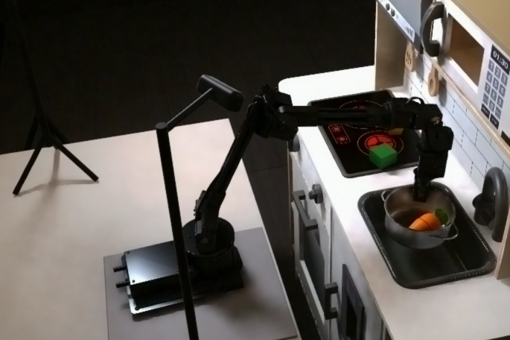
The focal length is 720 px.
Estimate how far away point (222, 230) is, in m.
1.307
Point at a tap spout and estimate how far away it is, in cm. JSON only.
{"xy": [491, 179], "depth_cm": 118.7}
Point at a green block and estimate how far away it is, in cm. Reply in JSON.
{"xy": [384, 154], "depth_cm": 137.6}
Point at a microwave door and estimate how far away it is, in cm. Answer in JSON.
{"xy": [479, 78], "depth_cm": 107.1}
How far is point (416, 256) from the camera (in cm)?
127.6
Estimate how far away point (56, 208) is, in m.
1.509
